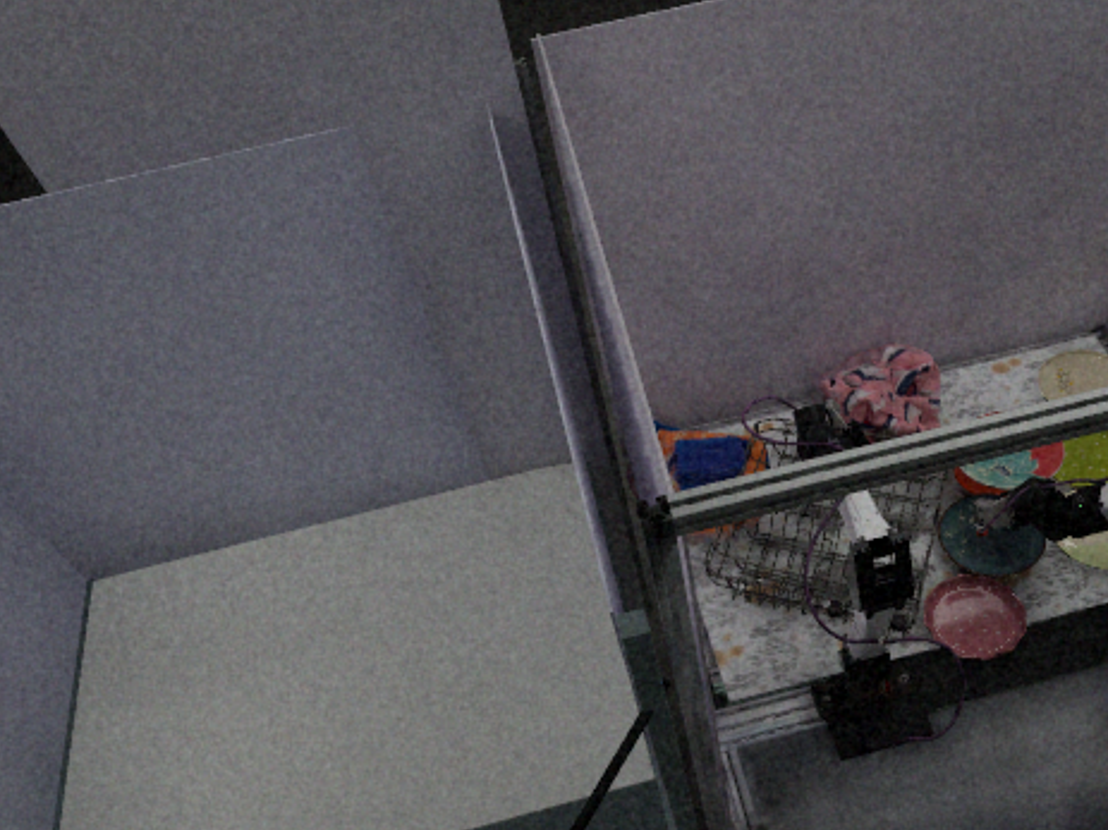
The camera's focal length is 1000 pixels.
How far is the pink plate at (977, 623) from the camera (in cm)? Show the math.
Actual size: about 19.5 cm
Opposite edges: (924, 617), (1026, 617)
Size in pixels = 1026 - 924 = 102 px
Distance = focal length * actual size / size in pixels = 1000 * 19.5 / 102 = 191.2 cm
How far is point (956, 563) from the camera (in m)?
2.025
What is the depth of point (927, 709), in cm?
187.8
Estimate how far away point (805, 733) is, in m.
1.878
